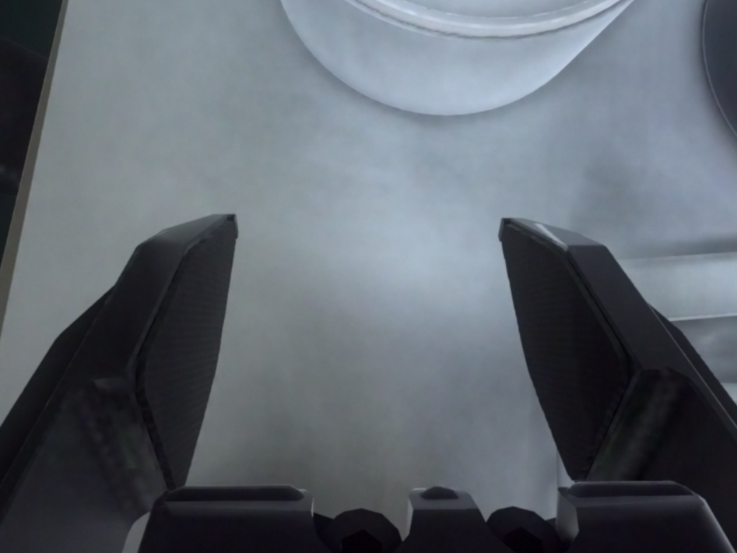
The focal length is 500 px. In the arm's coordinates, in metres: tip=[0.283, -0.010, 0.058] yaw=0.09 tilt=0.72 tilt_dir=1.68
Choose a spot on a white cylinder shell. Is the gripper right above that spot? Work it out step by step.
White cylinder shell: at (429, 79)
Going straight down, the gripper lands at: (361, 266)
Error right in the picture ≈ 0.025 m
Error up in the picture ≈ 0.072 m
Picture right, in the arm's axes = (cos(yaw), sin(yaw)) = (cos(0.09), sin(0.09)) = (0.996, 0.090)
Picture up, in the arm's axes = (-sin(yaw), cos(yaw)) = (-0.090, 0.996)
Move = error right * picture right + error up * picture up = 0.025 * (0.996, 0.090) + 0.072 * (-0.090, 0.996) = (0.018, 0.074) m
Target = tip + move = (0.283, -0.010) + (0.018, 0.074) = (0.301, 0.064) m
Length of the move = sqrt(0.018^2 + 0.074^2) = 0.076 m
Lined up (within 0.02 m)? 0.076 >= 0.02, so no
